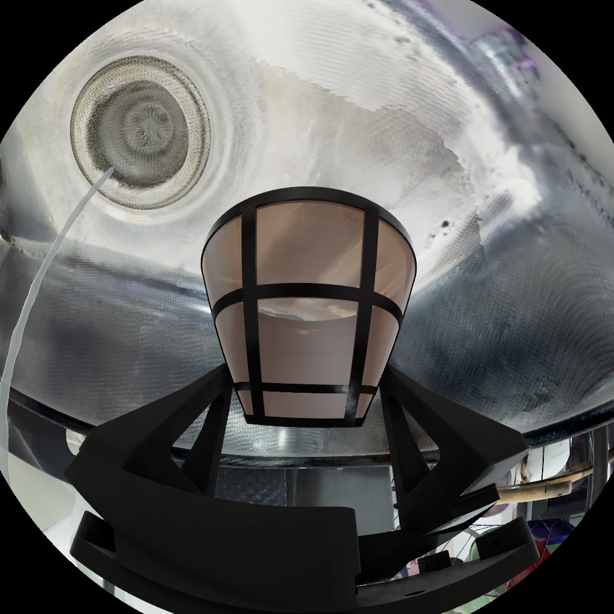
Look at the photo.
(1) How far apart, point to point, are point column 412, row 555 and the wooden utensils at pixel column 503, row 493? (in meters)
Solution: 0.212 meters
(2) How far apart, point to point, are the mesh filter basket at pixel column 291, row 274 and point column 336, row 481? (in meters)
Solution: 0.269 meters
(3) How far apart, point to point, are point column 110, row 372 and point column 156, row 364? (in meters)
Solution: 0.053 meters
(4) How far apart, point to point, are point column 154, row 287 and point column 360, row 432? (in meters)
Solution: 0.270 meters
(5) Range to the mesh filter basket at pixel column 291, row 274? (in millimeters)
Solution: 86 millimeters
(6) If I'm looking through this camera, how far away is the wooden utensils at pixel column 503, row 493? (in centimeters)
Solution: 13.4 centimeters
